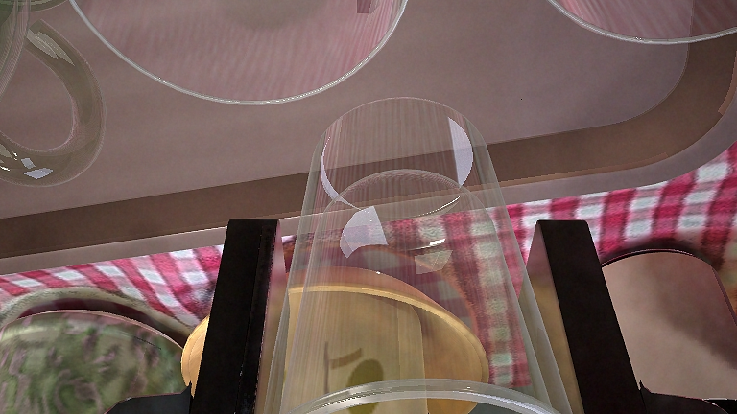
How far from the camera would you say the spot at (605, 323) is (inches)?
=> 3.4 in.
Taking depth into account, what's the distance between the spot at (589, 369) and the spot at (564, 294) (inches)?
=> 0.4 in.
Work out whether the spot at (564, 294) or the spot at (645, 355) is the more distant one.
=> The spot at (645, 355).
Which one is closer up, the spot at (634, 402) or the spot at (139, 172)?
=> The spot at (634, 402).
What's the distance to the spot at (589, 369) from the camera position (inches)?
=> 3.2 in.
Tell me how far into the scene the spot at (76, 377) sits, measured from the camera. In inches, please.
=> 13.9 in.
